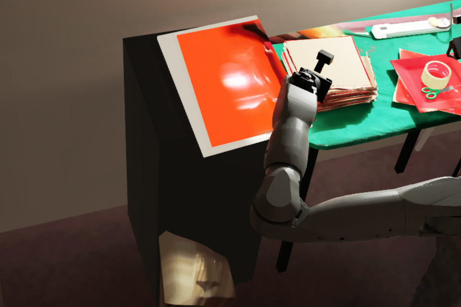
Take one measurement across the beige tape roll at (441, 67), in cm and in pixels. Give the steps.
Physical size: about 8.9 cm
Opposite edges: (423, 70), (448, 80)
Size in pixels = sqrt((448 - 423)^2 + (80 - 70)^2) = 27 px
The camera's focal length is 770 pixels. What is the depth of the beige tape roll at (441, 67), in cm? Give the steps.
Distance = focal length * physical size / size in pixels = 770 * 8.9 / 27 = 253.8 cm
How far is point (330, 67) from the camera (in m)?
2.516
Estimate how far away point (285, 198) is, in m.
1.746
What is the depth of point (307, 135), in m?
1.930
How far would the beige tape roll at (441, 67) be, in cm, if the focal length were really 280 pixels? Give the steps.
Distance = focal length * physical size / size in pixels = 280 * 8.9 / 27 = 92.3 cm
